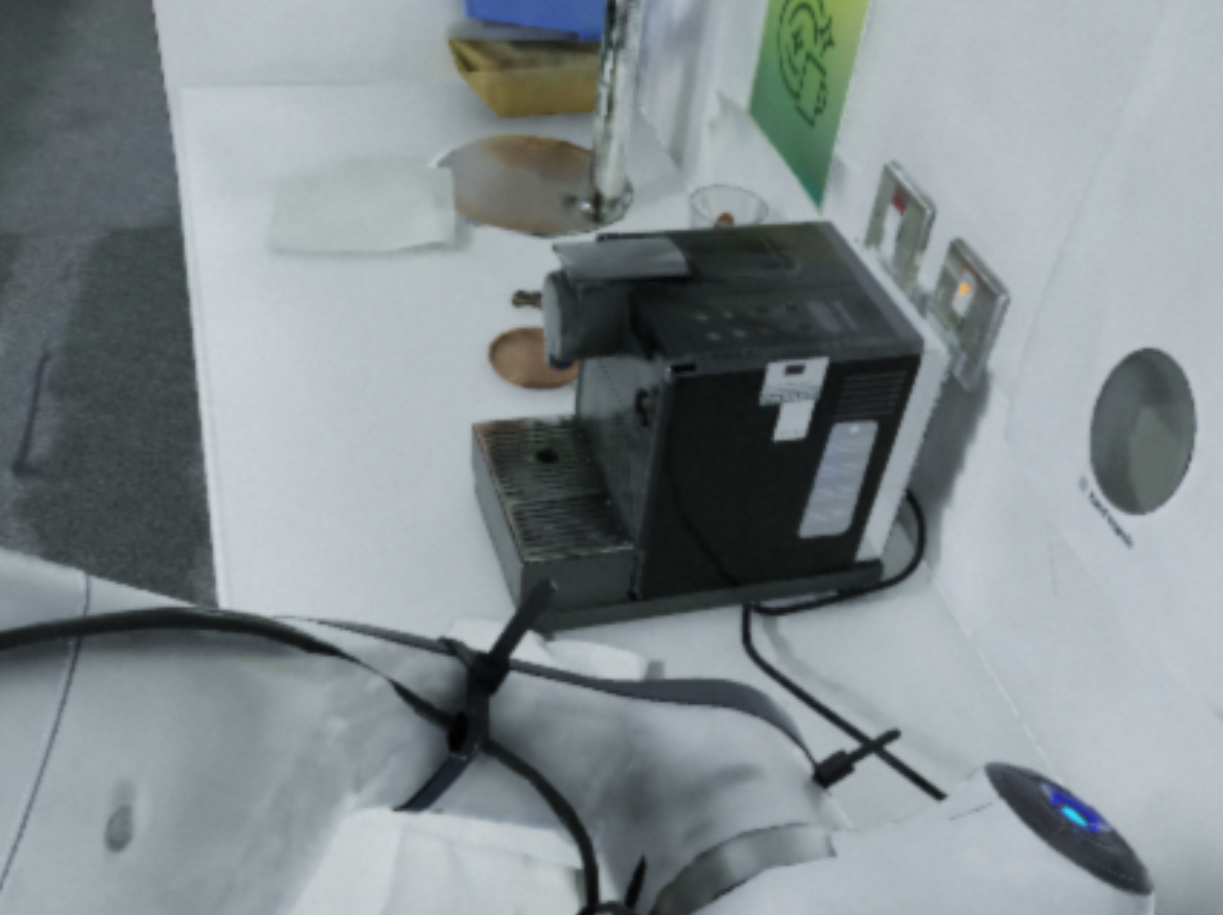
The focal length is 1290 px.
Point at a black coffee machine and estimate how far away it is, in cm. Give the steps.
Pixel: (761, 430)
Edges: (722, 606), (735, 227)
Size in pixels = sqrt((735 - 722)^2 + (606 - 227)^2) = 379 px
Physical size: about 28.8 cm
Distance from the camera = focal length * physical size / size in pixels = 1290 * 28.8 / 379 = 98.0 cm
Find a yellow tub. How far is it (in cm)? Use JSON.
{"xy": [499, 70], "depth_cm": 163.9}
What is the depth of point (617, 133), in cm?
138.1
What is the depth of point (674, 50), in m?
1.52
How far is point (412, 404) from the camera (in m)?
1.18
